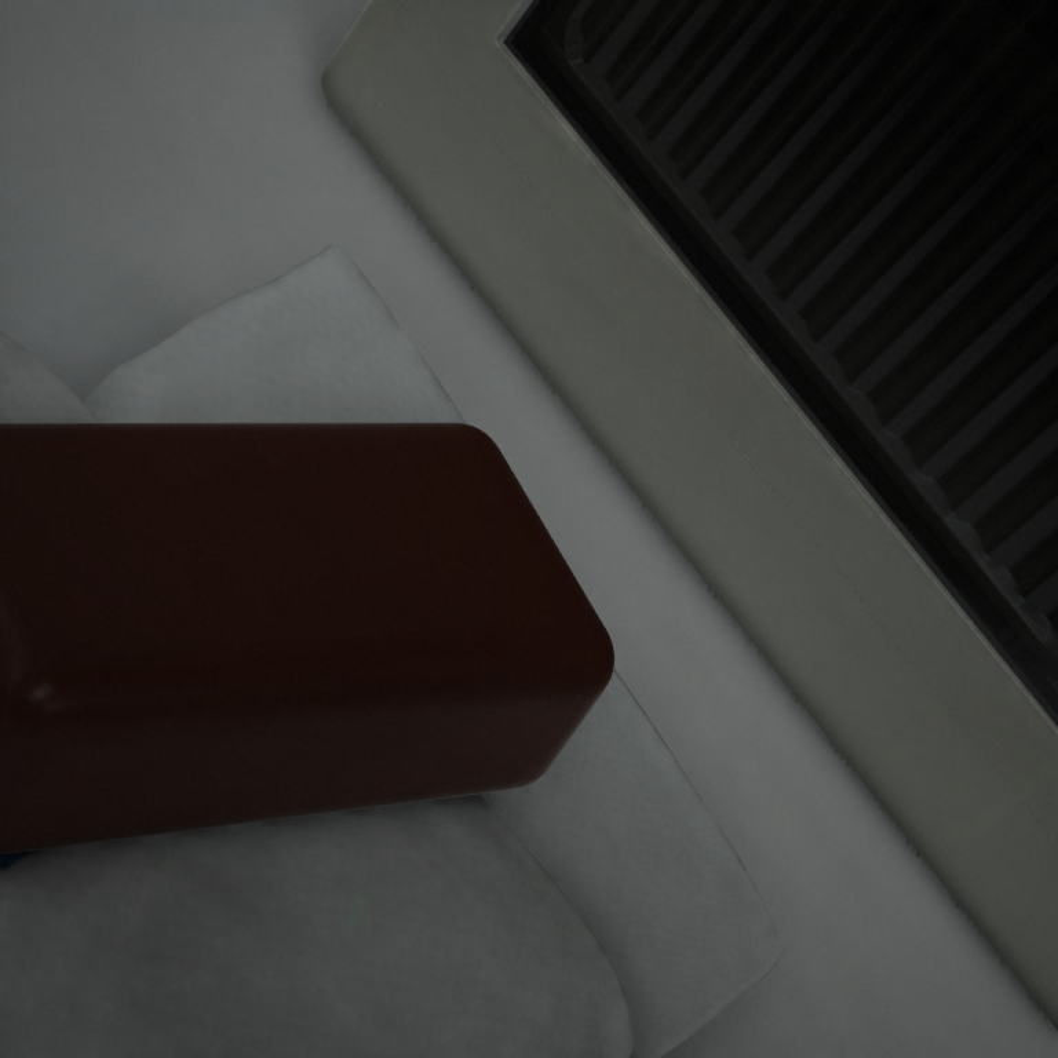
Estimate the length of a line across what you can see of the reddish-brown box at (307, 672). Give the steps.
True span ≈ 5.8 cm
Endpoints: (307, 423), (307, 815)
Apparent span = 815 − 423 = 392 px
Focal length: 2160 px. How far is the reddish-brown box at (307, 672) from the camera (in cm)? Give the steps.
Distance from the camera = focal length × true span ÷ apparent span = 2160 × 5.8 ÷ 392 = 32.0 cm
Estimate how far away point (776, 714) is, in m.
0.464
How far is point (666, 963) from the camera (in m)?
0.359
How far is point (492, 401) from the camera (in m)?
0.477
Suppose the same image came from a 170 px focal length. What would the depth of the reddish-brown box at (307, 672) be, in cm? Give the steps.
Distance from the camera = focal length × true span ÷ apparent span = 170 × 5.8 ÷ 392 = 2.5 cm
